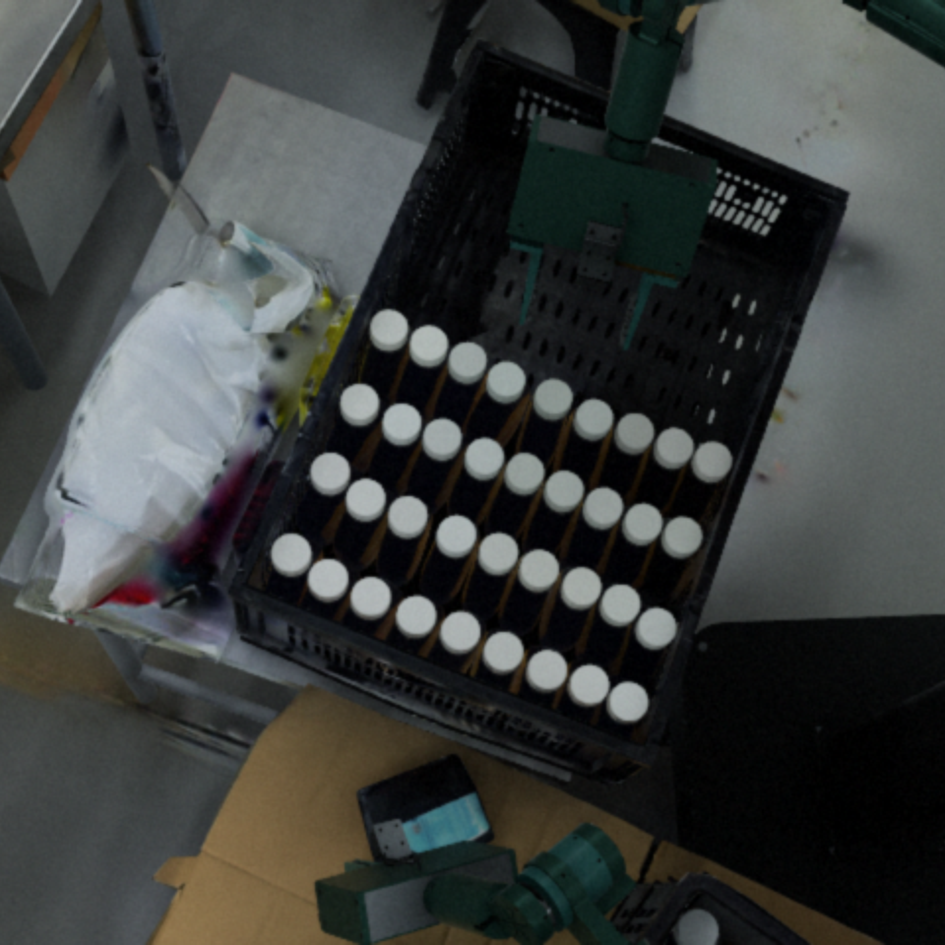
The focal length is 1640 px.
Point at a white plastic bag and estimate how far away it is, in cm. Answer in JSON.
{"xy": [182, 455], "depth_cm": 158.8}
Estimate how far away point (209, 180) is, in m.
1.805
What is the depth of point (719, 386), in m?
1.805
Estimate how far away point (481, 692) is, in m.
1.481
